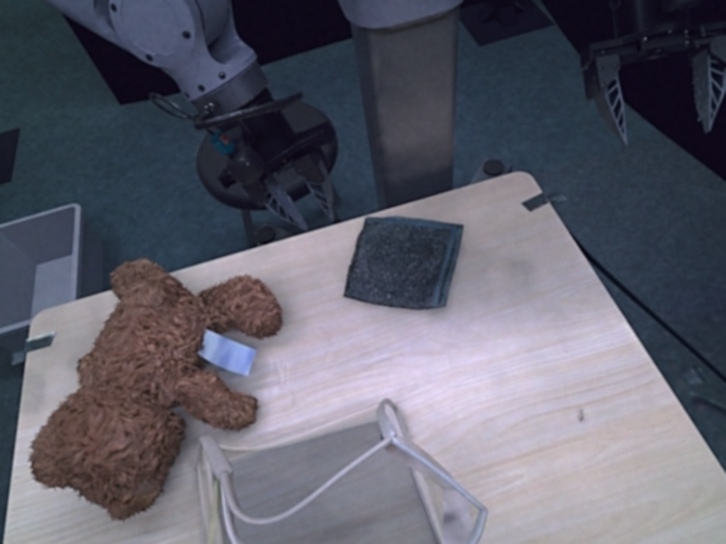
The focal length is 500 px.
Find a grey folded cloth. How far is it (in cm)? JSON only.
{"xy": [382, 278], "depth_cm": 71.2}
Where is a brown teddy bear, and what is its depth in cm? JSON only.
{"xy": [157, 368], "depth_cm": 57.4}
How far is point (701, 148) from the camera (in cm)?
150.6
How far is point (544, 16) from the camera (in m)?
2.026
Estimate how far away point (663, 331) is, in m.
1.256
